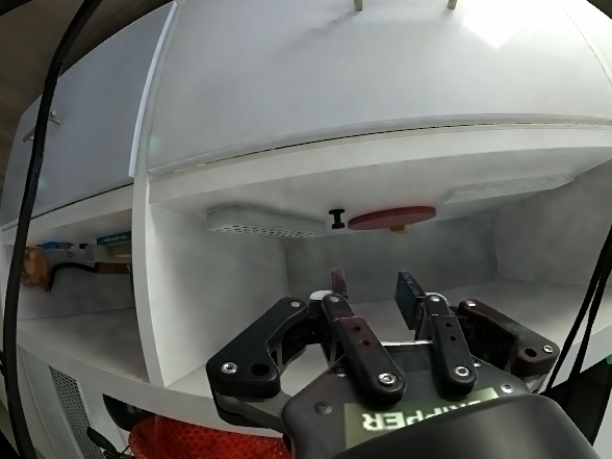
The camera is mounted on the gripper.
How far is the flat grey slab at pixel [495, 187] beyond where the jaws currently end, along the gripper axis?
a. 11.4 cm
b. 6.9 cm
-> a. 11.4 cm
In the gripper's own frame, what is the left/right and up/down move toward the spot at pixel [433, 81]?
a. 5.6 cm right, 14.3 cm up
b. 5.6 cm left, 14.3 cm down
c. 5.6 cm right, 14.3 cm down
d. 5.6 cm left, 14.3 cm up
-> a. 5.6 cm right, 14.3 cm up
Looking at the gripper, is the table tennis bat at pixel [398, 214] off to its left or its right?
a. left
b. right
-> b. right
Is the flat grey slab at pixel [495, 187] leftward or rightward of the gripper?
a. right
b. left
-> a. right
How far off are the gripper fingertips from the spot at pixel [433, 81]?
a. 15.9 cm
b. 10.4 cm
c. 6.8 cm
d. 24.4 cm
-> a. 15.9 cm
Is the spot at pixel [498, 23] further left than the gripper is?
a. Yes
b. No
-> b. No
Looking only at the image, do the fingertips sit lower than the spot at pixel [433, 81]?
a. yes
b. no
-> a. yes
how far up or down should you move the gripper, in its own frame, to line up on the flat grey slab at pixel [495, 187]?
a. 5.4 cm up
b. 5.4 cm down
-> a. 5.4 cm up
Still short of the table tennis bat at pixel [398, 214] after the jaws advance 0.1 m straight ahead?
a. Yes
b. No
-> a. Yes
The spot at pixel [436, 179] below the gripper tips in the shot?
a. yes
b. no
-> b. no
